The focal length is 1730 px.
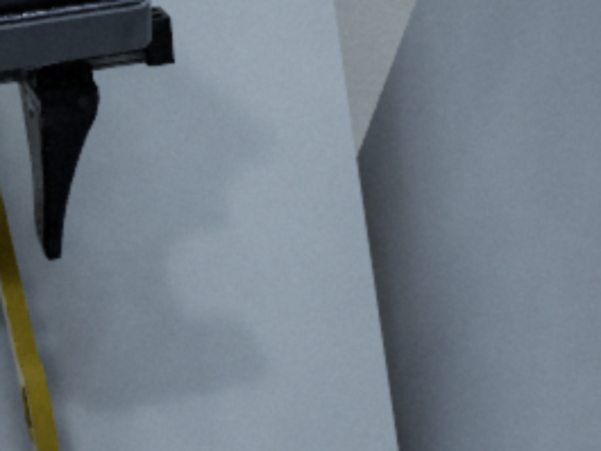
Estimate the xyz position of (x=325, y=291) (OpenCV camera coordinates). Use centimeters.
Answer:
(1.0, 2.8, 72.9)

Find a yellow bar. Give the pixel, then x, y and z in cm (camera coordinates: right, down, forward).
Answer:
[30, 366], at (-10.4, 5.4, 66.3)

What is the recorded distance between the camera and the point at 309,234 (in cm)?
74.0

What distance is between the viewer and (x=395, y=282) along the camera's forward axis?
791 millimetres

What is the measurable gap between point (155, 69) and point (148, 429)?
0.17 m

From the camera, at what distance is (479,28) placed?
2.180ft

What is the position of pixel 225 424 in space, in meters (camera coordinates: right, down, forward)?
(-0.030, 0.080, 0.692)

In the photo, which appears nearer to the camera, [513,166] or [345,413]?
[513,166]

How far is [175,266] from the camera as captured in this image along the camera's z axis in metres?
0.72

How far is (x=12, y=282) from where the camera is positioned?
683mm

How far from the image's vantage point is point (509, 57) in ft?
2.04

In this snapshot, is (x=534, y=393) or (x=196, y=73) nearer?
(x=534, y=393)

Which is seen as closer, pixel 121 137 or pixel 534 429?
pixel 534 429

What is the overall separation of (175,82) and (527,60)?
0.699 feet

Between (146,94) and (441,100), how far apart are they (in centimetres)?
13.3

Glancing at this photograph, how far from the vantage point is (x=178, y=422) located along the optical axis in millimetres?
689

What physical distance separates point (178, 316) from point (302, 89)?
0.420 feet

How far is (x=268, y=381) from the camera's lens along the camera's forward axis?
2.311 feet
